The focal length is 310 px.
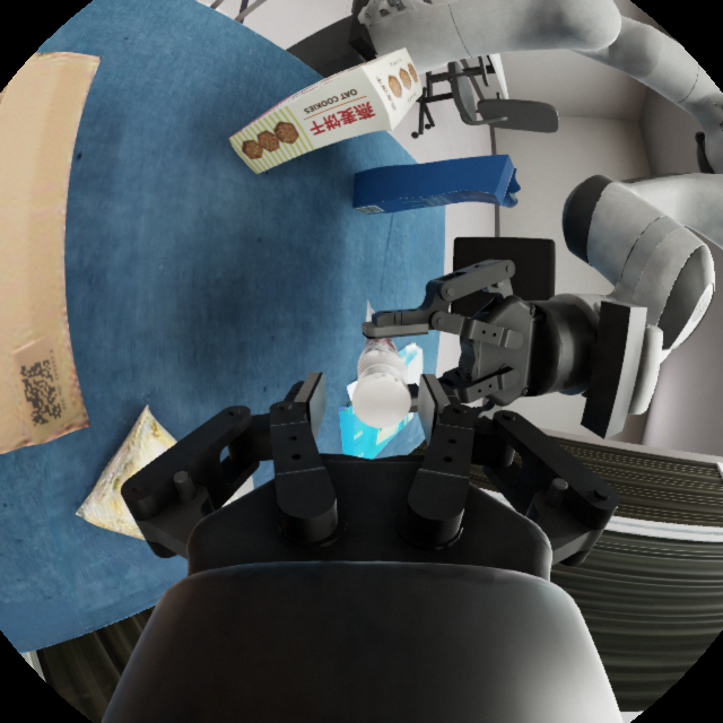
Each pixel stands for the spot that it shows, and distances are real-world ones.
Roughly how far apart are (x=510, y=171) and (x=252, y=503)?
1.289ft

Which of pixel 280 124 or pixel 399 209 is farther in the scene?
pixel 399 209

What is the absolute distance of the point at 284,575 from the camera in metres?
0.025

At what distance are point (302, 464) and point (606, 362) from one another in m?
0.197

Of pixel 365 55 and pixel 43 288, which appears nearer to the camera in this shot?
pixel 43 288

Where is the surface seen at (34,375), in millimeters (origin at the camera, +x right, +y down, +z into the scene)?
(-151, 7, 85)

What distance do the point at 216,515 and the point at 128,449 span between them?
7.30 inches

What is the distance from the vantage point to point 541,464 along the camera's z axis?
7.8 cm

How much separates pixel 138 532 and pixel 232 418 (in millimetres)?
178

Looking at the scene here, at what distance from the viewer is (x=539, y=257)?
3.283 feet

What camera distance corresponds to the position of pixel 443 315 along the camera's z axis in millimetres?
182

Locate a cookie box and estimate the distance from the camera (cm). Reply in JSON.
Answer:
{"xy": [379, 97], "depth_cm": 14.9}

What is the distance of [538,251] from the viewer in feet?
3.280

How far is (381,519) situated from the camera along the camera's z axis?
63 mm

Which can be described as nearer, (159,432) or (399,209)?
(159,432)

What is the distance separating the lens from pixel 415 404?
197mm

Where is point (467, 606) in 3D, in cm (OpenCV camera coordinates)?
(1.0, 2.2, 2.1)

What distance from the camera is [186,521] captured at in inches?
2.51
